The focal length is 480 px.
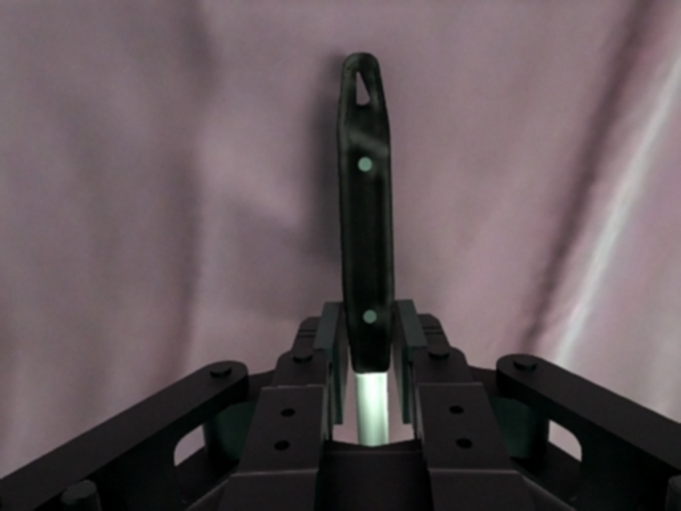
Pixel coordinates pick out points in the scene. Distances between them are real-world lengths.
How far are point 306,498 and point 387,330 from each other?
3.43 inches

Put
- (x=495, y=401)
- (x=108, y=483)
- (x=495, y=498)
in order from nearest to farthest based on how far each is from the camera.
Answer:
(x=495, y=498), (x=108, y=483), (x=495, y=401)

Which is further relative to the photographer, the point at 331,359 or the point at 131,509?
the point at 331,359

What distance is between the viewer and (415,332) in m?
0.129

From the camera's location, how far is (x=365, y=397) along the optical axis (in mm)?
151

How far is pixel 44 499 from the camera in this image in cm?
7.4

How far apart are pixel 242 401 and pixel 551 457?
69 millimetres

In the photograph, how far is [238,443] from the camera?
0.357 feet

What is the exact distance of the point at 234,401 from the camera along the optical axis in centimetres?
10.6

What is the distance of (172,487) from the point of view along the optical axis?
94mm

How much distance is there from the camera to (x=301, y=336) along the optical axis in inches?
5.49

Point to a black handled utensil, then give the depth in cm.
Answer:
(369, 246), 14.5 cm

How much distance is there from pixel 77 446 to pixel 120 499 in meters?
0.012

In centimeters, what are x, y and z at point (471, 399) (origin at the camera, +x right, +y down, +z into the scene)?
(2.3, 2.5, 8.6)

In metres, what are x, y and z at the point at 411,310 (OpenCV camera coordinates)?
(0.021, 0.016, 0.143)

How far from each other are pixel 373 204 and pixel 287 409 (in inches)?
2.92

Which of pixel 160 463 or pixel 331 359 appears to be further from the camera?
pixel 331 359

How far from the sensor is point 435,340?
0.435 feet
